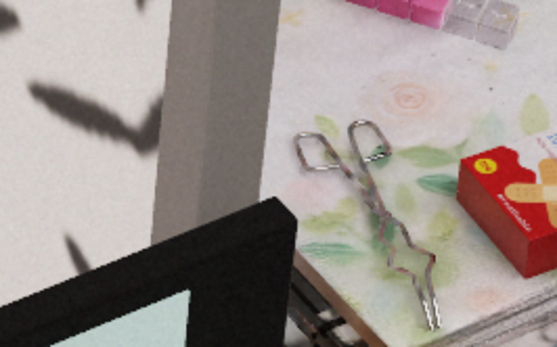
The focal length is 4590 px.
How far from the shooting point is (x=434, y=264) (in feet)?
11.795

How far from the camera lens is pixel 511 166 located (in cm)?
361.9

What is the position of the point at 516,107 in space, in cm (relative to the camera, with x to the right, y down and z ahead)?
(19.4, -5.4, 373.7)

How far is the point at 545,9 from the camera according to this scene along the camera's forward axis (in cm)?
382.9

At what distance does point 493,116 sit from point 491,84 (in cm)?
3.8

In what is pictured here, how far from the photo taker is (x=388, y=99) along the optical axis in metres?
3.732

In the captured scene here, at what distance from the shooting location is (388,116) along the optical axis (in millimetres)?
3717

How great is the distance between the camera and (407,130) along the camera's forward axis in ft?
12.158

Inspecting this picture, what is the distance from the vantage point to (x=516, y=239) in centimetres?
357.9

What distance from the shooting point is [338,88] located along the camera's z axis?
3.736 metres

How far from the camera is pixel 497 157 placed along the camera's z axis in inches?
142.70

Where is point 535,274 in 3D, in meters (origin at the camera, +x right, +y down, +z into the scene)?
(0.201, 0.080, 3.592)

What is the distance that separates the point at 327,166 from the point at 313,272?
110 millimetres

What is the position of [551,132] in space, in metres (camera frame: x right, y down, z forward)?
(0.217, -0.033, 3.651)
